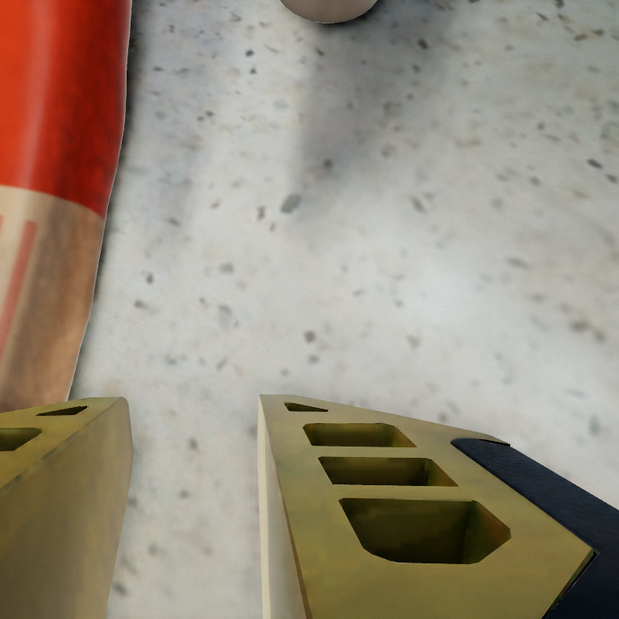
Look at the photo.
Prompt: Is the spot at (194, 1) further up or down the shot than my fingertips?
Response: up

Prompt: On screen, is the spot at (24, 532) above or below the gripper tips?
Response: below

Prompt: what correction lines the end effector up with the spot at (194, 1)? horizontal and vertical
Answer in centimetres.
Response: left 0.5; up 7.0

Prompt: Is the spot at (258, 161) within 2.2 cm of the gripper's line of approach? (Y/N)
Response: N

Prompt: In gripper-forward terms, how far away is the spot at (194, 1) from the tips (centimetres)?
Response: 8.1

